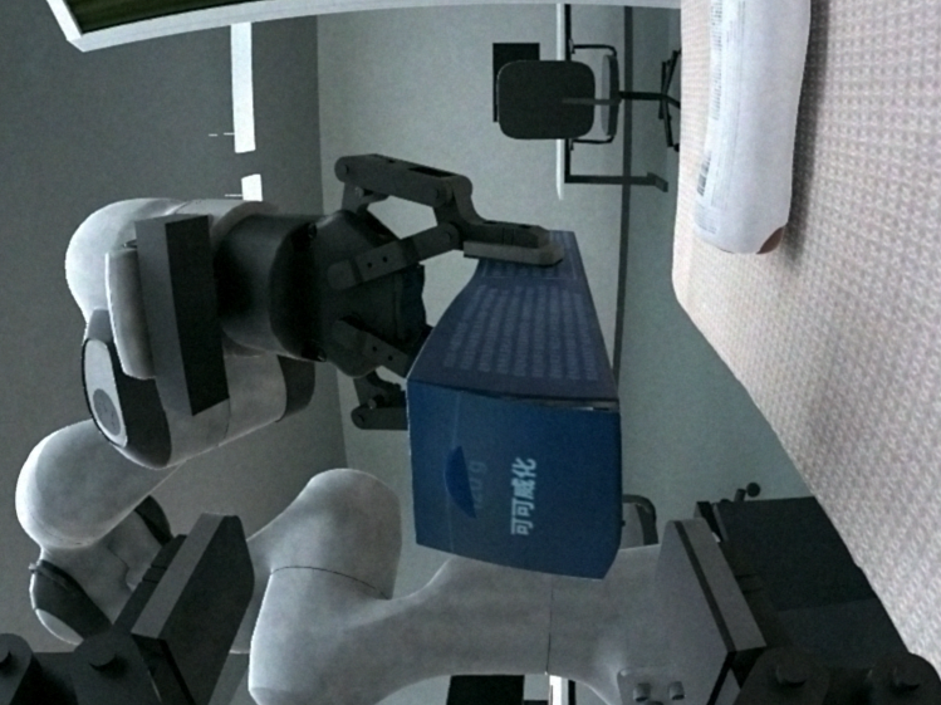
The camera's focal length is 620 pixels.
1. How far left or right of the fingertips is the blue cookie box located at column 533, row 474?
Should be 0.7 in to the right.
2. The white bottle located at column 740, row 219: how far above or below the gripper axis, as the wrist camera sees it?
Jog 1.0 in up.
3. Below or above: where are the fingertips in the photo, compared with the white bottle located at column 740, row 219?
In the photo, the fingertips are below the white bottle located at column 740, row 219.
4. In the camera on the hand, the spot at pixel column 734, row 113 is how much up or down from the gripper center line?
I'd say 3.4 in up.
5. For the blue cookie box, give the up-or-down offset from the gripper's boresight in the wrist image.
Shift 0.2 in up to line up.
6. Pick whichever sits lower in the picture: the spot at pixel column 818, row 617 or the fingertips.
The spot at pixel column 818, row 617 is lower in the picture.
